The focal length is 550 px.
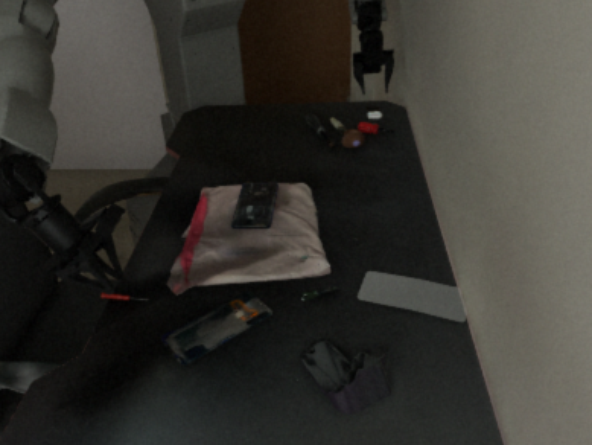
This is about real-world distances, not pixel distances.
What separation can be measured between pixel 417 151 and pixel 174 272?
0.630 metres

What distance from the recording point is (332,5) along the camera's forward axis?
2.377 metres

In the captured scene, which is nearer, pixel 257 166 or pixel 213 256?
pixel 213 256

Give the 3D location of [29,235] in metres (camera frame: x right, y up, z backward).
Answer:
(-0.625, -0.030, -1.269)

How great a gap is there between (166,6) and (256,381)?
1050 millimetres

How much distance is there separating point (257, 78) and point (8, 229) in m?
1.609

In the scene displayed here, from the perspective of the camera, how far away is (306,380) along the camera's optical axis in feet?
2.386

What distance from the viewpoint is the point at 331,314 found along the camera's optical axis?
32.46 inches

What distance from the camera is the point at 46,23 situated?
3.292 ft

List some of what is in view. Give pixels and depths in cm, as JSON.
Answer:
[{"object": "phone back cover", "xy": [201, 339], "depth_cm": 79.2}, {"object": "open black phone", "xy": [247, 208], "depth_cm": 105.4}, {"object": "light grey rectangular sheet", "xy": [390, 284], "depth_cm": 87.1}, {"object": "crumpled cloth", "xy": [358, 389], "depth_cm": 68.8}, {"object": "folded pale pink cloth", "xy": [209, 232], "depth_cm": 100.3}]

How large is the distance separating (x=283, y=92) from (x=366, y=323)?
1.970 meters

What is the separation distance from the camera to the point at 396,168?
1180 millimetres

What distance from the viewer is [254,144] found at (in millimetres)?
1309

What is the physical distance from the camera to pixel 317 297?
856 mm

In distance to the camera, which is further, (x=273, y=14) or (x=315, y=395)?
(x=273, y=14)

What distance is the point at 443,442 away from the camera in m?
0.647

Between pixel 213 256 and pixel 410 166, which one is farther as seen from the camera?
pixel 410 166

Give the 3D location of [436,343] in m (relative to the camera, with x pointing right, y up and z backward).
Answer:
(0.194, -0.168, -0.770)
